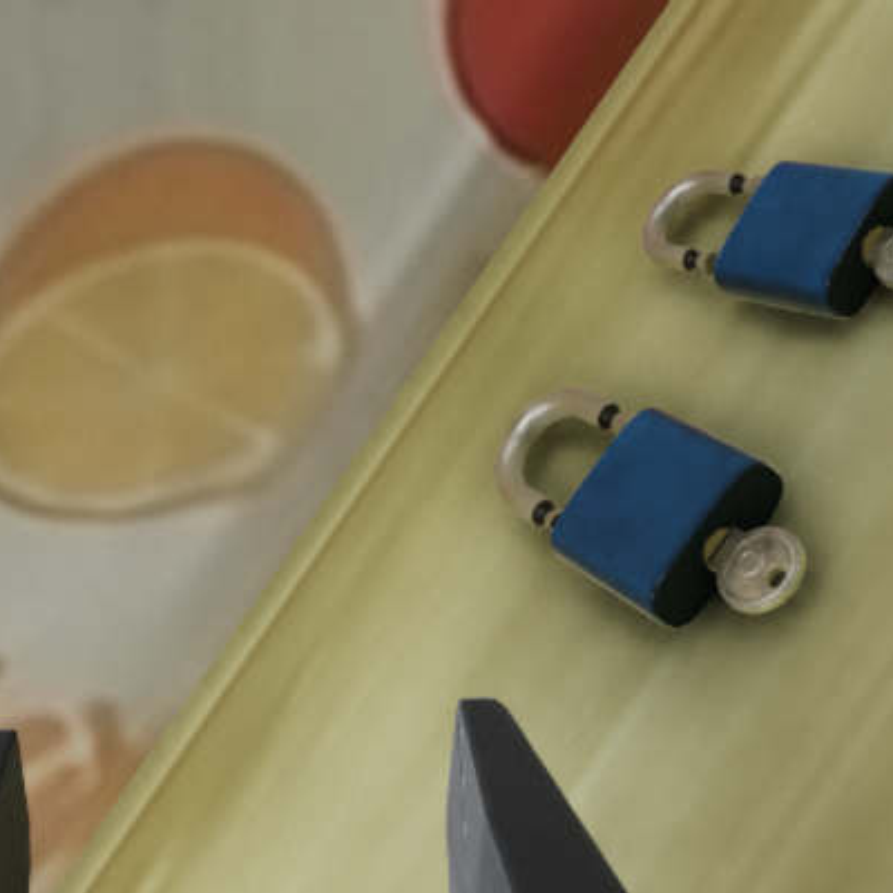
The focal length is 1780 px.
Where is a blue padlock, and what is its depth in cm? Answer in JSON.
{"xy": [679, 521], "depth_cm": 31.9}
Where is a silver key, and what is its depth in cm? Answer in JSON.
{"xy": [749, 581], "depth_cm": 31.0}
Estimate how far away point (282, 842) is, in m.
0.37
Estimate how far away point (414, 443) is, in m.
0.41
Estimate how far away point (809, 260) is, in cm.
33.1
